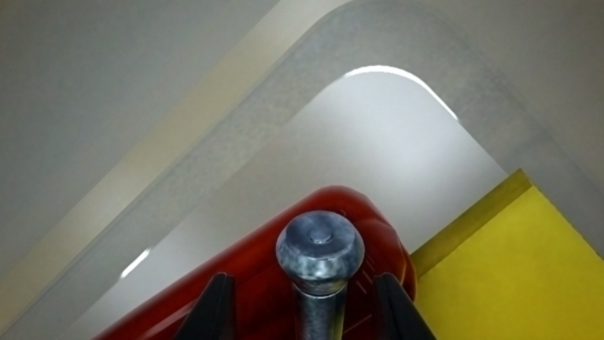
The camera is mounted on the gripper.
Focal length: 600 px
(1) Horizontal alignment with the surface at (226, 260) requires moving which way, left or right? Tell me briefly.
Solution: For the surface at (226, 260), it's left.
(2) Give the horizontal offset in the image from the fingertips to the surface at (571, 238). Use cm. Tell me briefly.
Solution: That's 4.5 cm to the right.
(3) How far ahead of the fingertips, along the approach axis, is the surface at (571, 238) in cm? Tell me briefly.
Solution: 1.7 cm in the pointing direction.
